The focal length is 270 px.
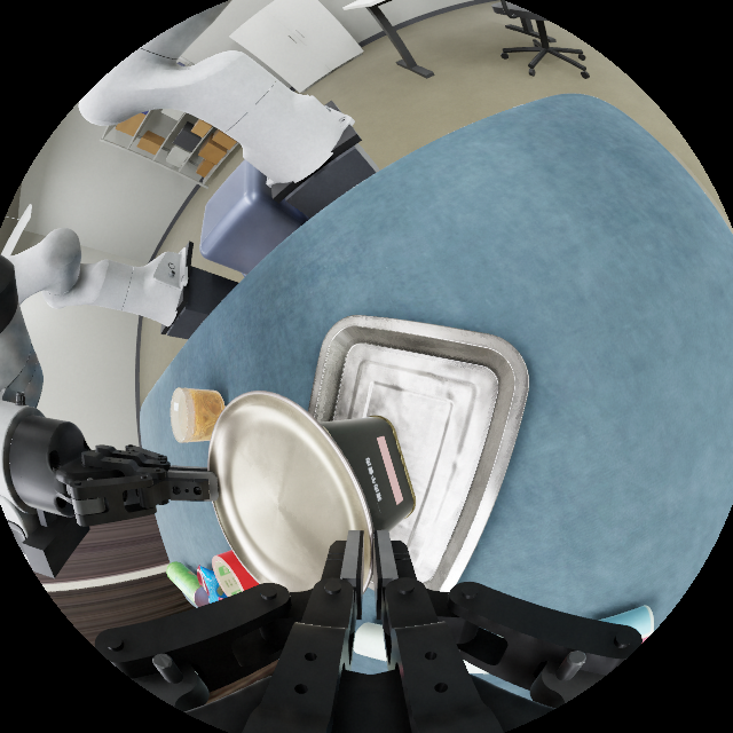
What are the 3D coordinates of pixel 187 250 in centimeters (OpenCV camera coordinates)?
(-47.3, -30.7, 55.6)

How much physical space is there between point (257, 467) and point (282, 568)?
7.3 cm

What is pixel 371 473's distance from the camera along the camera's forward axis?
0.575ft

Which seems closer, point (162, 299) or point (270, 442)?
point (270, 442)

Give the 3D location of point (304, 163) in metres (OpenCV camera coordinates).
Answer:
(-0.092, -0.298, 0.310)

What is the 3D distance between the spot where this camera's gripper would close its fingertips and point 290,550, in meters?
0.07

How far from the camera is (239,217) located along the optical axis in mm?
416

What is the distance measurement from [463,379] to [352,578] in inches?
6.69

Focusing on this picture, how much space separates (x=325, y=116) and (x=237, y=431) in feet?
1.39

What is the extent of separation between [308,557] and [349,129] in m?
0.50

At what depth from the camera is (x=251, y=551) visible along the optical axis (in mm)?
151

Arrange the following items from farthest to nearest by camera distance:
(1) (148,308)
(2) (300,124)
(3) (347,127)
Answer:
(1) (148,308) → (3) (347,127) → (2) (300,124)

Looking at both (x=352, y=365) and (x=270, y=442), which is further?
(x=352, y=365)

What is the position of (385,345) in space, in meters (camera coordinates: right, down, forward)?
(0.017, -0.019, 0.242)

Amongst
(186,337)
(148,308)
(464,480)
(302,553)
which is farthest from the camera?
(186,337)

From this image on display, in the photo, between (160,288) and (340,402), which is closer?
(340,402)

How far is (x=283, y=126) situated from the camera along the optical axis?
249 mm

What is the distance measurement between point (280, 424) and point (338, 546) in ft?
0.24

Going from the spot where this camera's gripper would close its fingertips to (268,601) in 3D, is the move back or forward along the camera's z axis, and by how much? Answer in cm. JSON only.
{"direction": "back", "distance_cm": 4.5}

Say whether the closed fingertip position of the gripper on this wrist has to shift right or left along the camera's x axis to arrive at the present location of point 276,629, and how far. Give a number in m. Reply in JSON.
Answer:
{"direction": "left", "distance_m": 0.026}

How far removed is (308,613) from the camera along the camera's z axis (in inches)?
1.90

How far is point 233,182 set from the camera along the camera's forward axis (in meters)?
0.44

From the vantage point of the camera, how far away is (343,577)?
2.64 inches

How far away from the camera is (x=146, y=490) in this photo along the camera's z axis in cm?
11.5

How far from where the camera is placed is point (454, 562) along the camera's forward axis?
17.2cm

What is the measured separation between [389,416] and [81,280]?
2.357 ft

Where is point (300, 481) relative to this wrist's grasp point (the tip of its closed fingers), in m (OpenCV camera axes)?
(-0.036, -0.019, 0.036)
